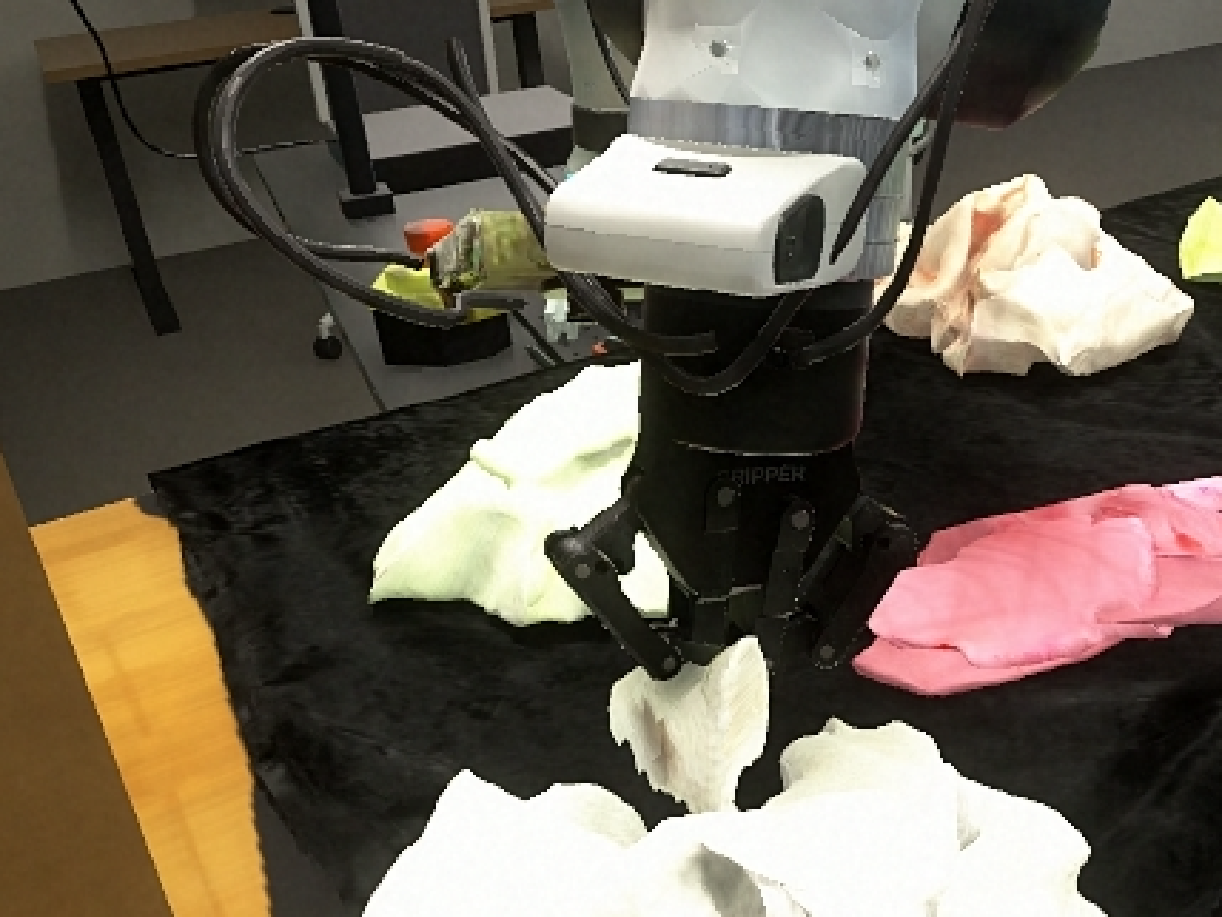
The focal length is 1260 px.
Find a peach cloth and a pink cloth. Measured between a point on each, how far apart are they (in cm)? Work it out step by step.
Peach cloth: pixel (1021, 286), depth ≈ 75.8 cm
Pink cloth: pixel (1103, 573), depth ≈ 56.2 cm
Gap in the image plane ≈ 16.1 cm
Depth gap = 75.8 - 56.2 = 19.6 cm
Distance = √(gap in the image plane² + depth gap²) = √(16.1² + 19.6²) = 25.4 cm
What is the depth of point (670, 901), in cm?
33.5
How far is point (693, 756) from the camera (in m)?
0.405
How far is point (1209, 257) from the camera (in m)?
0.895
